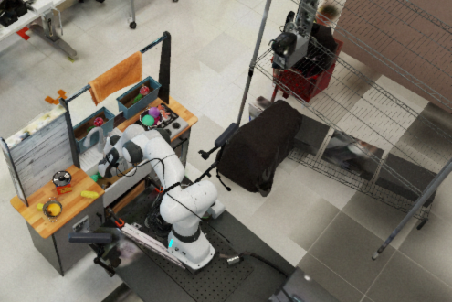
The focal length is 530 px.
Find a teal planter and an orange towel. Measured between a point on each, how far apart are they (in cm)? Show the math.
Teal planter: at (131, 107), depth ≈ 291.7 cm
Orange towel: at (118, 74), depth ≈ 261.4 cm
Offset across the image ≈ 14.4 cm
Depth offset = 291.7 - 261.4 = 30.3 cm
Straight-line distance = √(offset across the image² + depth offset²) = √(14.4² + 30.3²) = 33.5 cm
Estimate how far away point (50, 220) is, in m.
2.673
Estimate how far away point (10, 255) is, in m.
3.166
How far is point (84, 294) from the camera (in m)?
3.048
